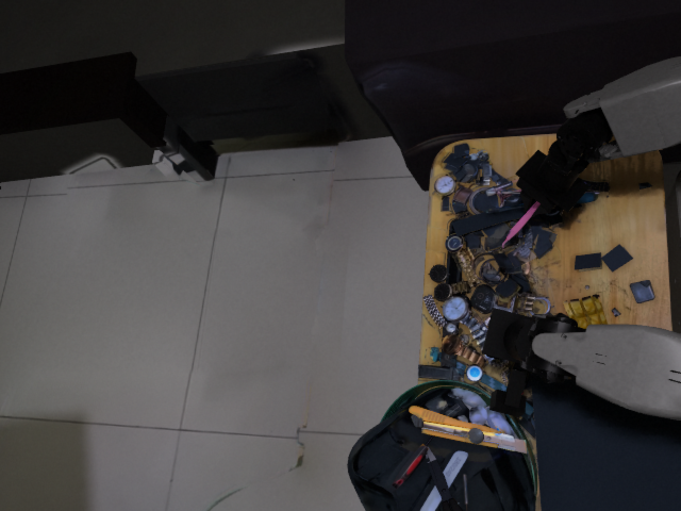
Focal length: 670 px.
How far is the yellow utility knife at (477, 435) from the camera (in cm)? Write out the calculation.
Real size ≈ 18.8 cm
Edge pixels: (410, 416), (526, 450)
Size in pixels = √((526 − 410)² + (450 − 416)²) = 121 px
Depth = focal length × real size ÷ size in pixels = 670 × 18.8 ÷ 121 = 104.1 cm
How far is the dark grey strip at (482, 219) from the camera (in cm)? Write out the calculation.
Real size ≈ 12.7 cm
Edge pixels: (454, 228), (521, 209)
Size in pixels = √((521 − 454)² + (228 − 209)²) = 70 px
Depth = focal length × real size ÷ size in pixels = 670 × 12.7 ÷ 70 = 121.6 cm
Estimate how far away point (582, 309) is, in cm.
115.9
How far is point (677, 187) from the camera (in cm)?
123.8
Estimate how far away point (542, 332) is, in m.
0.788
